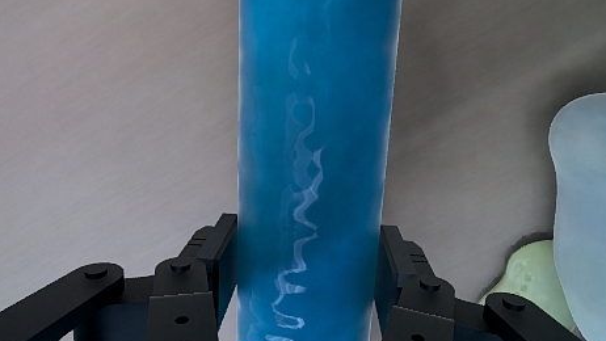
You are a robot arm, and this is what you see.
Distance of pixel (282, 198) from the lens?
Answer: 121 millimetres
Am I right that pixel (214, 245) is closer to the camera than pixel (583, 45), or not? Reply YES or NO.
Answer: YES
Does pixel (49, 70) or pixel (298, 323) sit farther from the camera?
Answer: Pixel (49, 70)
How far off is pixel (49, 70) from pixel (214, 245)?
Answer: 146 millimetres
